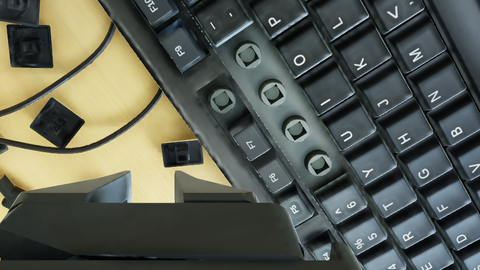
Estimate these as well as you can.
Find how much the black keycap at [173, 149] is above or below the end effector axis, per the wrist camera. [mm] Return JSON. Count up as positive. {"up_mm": 5}
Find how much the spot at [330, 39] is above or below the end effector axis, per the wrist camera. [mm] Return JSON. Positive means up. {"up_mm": 59}
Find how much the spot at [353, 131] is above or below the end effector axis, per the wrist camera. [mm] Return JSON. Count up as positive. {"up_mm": 22}
